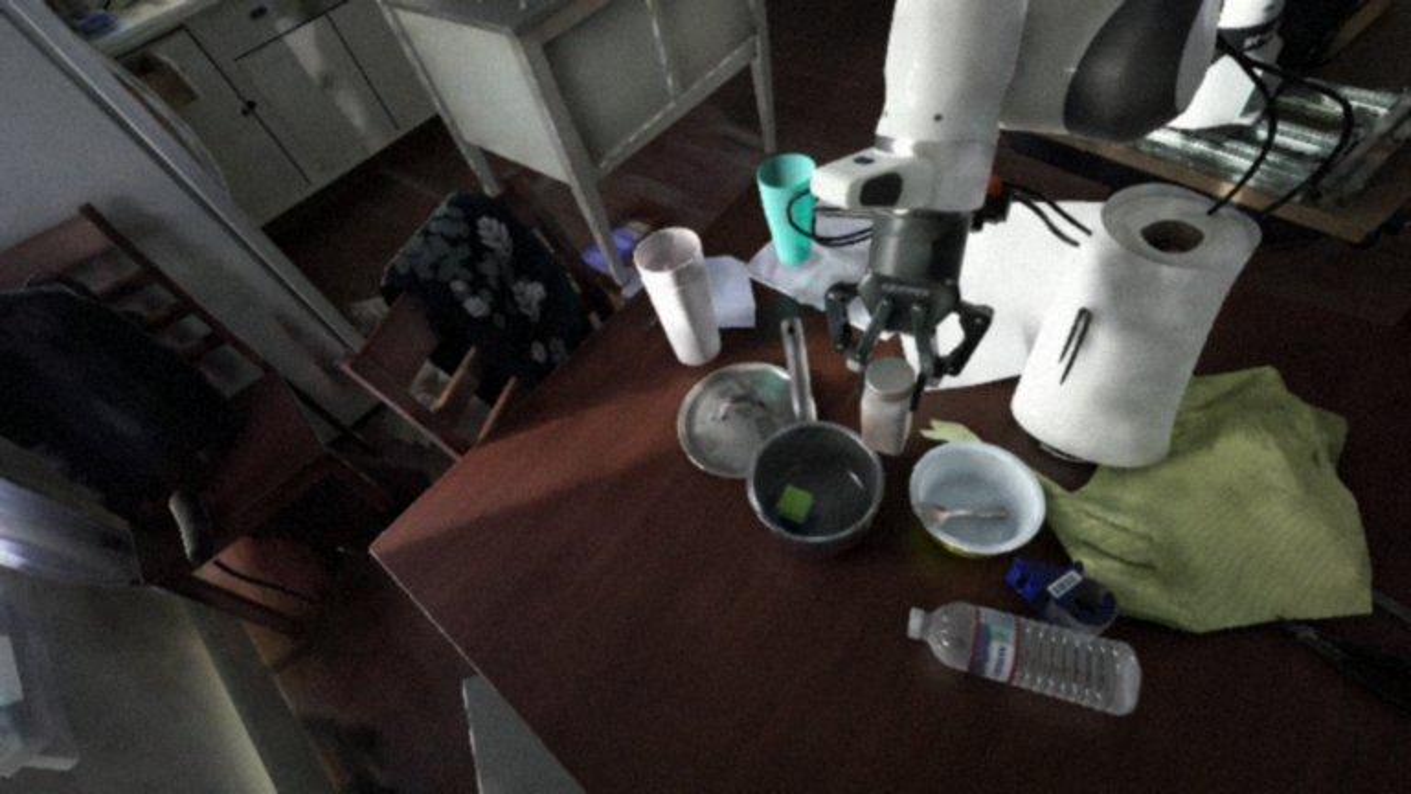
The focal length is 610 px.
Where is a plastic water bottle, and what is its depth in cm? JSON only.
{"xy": [1105, 662], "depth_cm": 54.6}
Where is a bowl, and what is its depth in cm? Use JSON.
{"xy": [1016, 489], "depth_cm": 68.8}
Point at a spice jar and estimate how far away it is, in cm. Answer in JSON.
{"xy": [891, 421], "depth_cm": 55.3}
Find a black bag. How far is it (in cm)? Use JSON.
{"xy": [109, 401], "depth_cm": 120.3}
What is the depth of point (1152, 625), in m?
0.610
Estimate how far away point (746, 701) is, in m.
0.641
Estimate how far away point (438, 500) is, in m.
0.875
